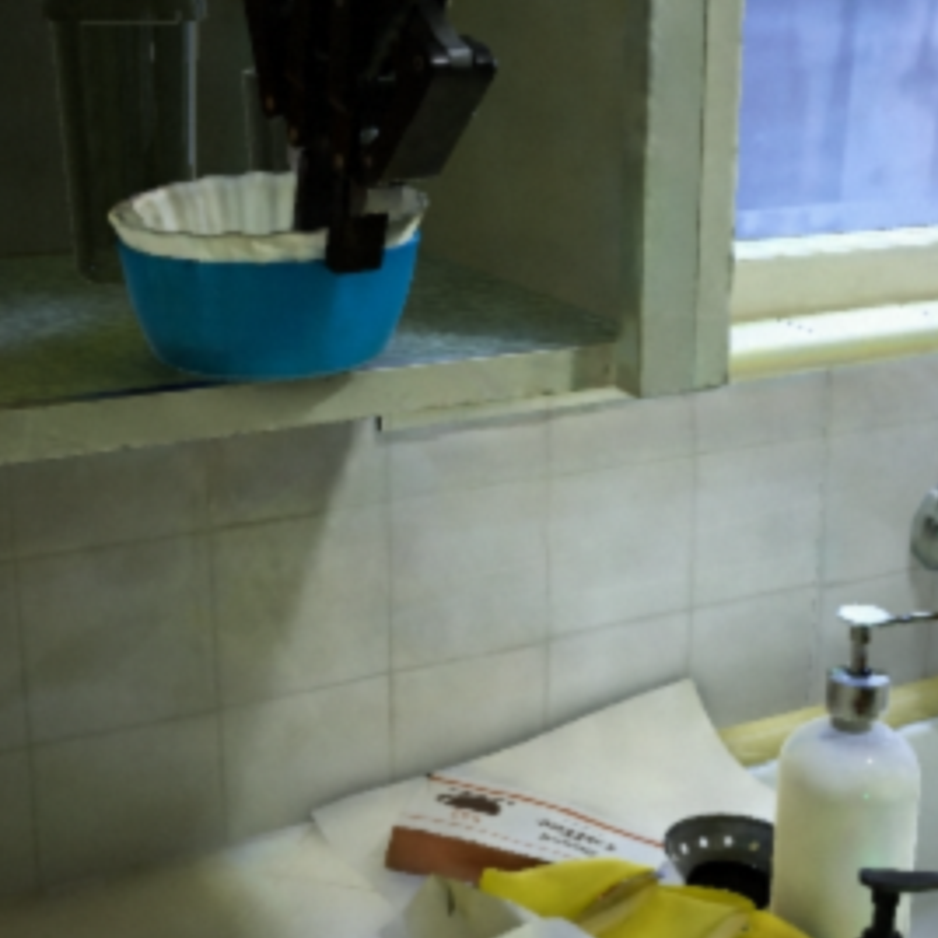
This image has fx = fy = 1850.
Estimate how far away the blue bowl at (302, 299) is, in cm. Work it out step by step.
Real size ≈ 10.4 cm
Edge pixels: (133, 308), (402, 305)
Apparent size = √((402 − 133)² + (308 − 305)²) = 269 px
Distance = focal length × real size / apparent size = 1850 × 10.4 / 269 = 71.5 cm
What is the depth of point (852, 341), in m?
1.26
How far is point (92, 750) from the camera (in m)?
1.05
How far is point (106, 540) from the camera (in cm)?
102.4
